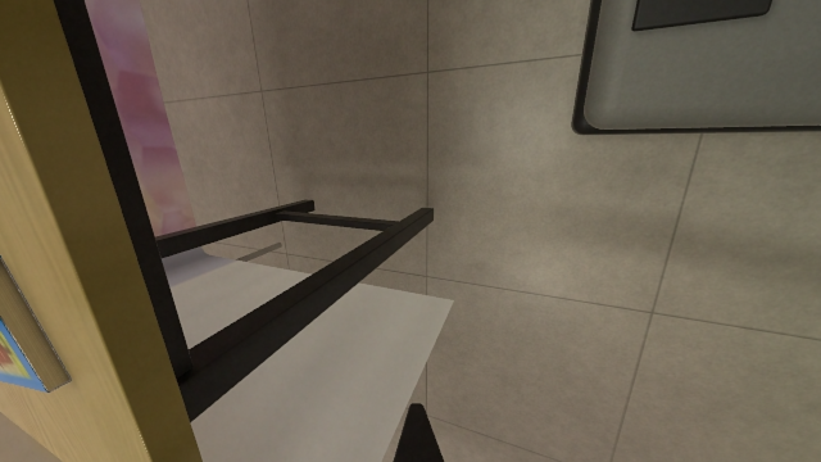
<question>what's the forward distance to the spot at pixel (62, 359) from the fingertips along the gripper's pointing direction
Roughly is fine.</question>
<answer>2 inches</answer>
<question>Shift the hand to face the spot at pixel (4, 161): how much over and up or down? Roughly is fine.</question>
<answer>Left: 7 inches, up: 4 inches</answer>
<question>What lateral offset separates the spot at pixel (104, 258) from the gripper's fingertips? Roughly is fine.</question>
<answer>Left: 6 inches</answer>
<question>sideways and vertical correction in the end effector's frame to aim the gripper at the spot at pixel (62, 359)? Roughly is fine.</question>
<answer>Left: 8 inches, down: 1 inch</answer>
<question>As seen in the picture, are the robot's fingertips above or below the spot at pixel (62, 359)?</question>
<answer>Below</answer>
